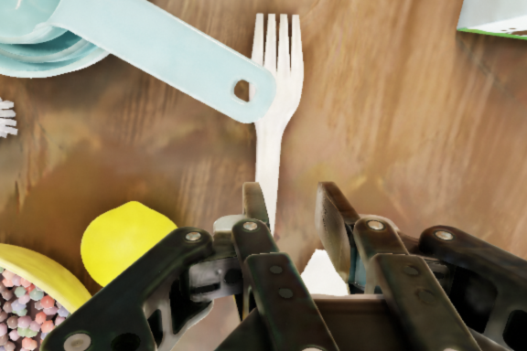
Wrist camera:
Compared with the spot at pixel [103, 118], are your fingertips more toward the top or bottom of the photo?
bottom

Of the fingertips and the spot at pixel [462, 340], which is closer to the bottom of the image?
the spot at pixel [462, 340]

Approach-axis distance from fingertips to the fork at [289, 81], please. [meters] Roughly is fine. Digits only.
0.04

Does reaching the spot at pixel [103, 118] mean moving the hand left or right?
left

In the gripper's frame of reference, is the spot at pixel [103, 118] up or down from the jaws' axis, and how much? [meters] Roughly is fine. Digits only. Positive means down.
-0.02

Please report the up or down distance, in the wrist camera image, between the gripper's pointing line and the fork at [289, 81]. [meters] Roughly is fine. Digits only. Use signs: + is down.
-0.04

